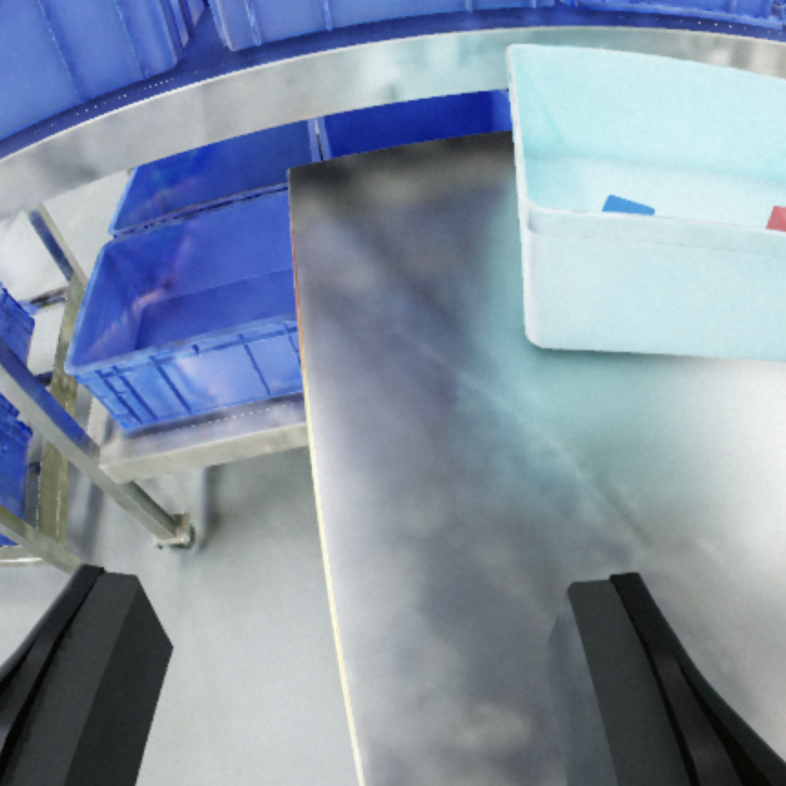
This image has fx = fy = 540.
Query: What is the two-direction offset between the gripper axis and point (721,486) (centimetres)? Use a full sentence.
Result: The in-plane displacement from the gripper axis to point (721,486) amounts to 17.7 centimeters to the right and 9.0 centimeters down.
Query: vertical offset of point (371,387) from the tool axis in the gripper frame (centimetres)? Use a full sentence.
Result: The gripper's vertical error to point (371,387), expressed in its own frame, is 7.8 centimeters down.
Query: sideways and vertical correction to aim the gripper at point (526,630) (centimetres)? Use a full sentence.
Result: In the plane perpendicular to the gripper's axis, the tool must move to align with point (526,630) by 6.5 centimeters to the right and 12.5 centimeters down.
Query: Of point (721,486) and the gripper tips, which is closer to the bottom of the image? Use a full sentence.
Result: The gripper tips are closer to the bottom edge than point (721,486).
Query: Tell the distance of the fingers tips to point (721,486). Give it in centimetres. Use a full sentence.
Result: Measured at the fingertips, my distance to point (721,486) is 23.4 centimeters.
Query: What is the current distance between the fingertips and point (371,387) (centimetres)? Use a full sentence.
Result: Point (371,387) sits 21.8 centimeters from the gripper's fingertips.
